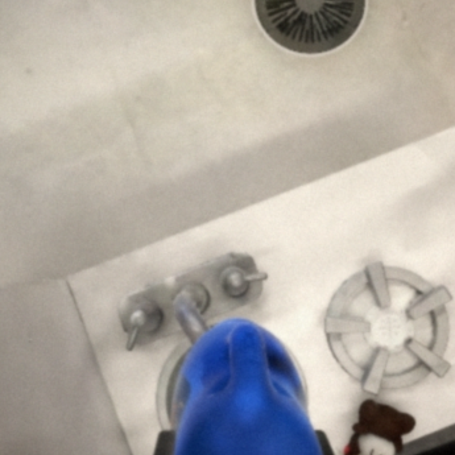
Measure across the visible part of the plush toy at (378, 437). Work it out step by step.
True span ≈ 5.5 cm
Endpoints: (353, 424), (402, 450)
Apparent span = √((402 − 353)² + (450 − 424)²) = 55 px
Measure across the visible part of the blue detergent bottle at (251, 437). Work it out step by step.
True span ≈ 3.9 cm
Endpoints: (175, 439), (316, 436)
Apparent span = √((316 − 175)² + (439 − 436)²) = 141 px
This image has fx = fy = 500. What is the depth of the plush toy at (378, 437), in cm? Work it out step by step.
Distance = focal length × true span / apparent span = 500 × 5.5 / 55 = 50.0 cm
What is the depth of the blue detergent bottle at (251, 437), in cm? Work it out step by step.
Distance = focal length × true span / apparent span = 500 × 3.9 / 141 = 13.8 cm
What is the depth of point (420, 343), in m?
0.525
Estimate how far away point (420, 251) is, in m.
0.556
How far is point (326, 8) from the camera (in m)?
1.021
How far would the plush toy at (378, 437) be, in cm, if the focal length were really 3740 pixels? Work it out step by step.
Distance = focal length × true span / apparent span = 3740 × 5.5 / 55 = 374.0 cm
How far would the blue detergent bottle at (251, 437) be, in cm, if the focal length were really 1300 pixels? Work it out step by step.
Distance = focal length × true span / apparent span = 1300 × 3.9 / 141 = 36.0 cm
